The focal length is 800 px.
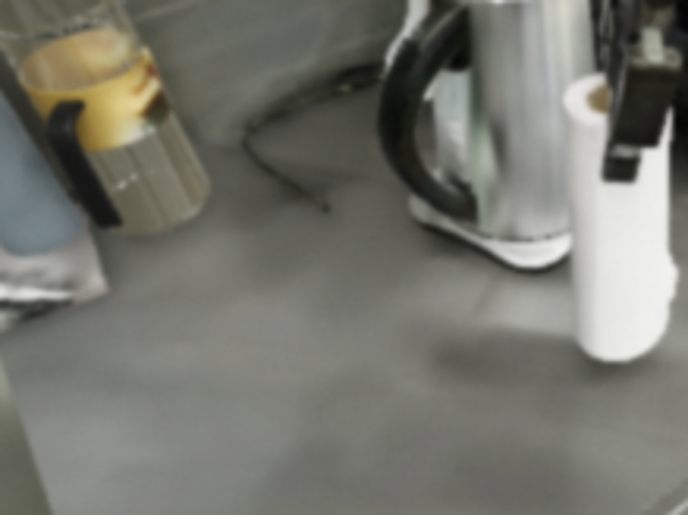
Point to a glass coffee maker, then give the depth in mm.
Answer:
(95, 83), 730 mm

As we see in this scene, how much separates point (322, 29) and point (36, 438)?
0.483 m

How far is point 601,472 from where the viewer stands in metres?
0.539

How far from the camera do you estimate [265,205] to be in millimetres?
835

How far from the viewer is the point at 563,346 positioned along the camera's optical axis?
626mm

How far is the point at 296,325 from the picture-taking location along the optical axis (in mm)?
712

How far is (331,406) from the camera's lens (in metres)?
0.642

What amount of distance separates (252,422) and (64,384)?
16.3 cm

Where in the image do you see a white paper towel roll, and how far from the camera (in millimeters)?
(611, 237), 495 millimeters

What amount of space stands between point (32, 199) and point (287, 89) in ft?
0.909

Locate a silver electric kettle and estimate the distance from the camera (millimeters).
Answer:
(519, 73), 593 millimeters

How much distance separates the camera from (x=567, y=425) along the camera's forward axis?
57.4cm

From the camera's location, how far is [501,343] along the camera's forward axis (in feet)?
2.115

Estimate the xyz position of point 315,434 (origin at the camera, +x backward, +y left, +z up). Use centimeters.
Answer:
(-62.7, 1.5, -13.3)

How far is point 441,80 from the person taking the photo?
0.624 meters

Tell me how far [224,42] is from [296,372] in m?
0.375

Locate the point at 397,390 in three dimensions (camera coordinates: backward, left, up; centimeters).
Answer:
(-63.7, -4.6, -10.4)
